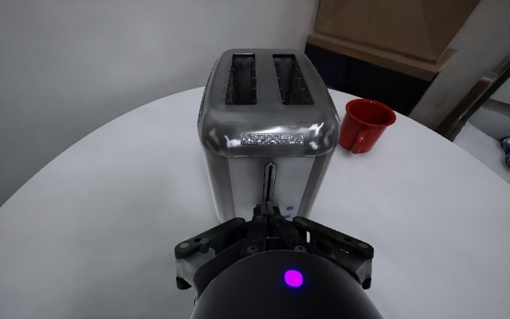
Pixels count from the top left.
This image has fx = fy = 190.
- How far forward, along the gripper's axis, is point x=402, y=270 from the tips of the jaws?
[1] 2 centimetres [2] 4 centimetres
- 2
- Teleop check — nudging the hand 20 centimetres forward, would it still be short of the red mug?
[1] No [2] Yes
- 1
- With depth held fixed, what translation aligns the gripper with the red mug?
[1] left: 19 centimetres, then up: 9 centimetres [2] right: 19 centimetres, then down: 9 centimetres [3] right: 19 centimetres, then up: 9 centimetres [4] left: 19 centimetres, then down: 9 centimetres
- 3
- Do I correct left or right to get aligned with point x=325, y=185?
[1] left [2] right
- 2
- What's the horizontal offset of point x=213, y=89 from the tool tip in this view?
[1] right: 6 centimetres [2] left: 6 centimetres
- 2
- does the gripper need to shift right to line up with point x=402, y=270
[1] Yes [2] No
- 1
- Estimate depth: point x=213, y=89.
[1] 74 centimetres [2] 20 centimetres [3] 39 centimetres
- 2
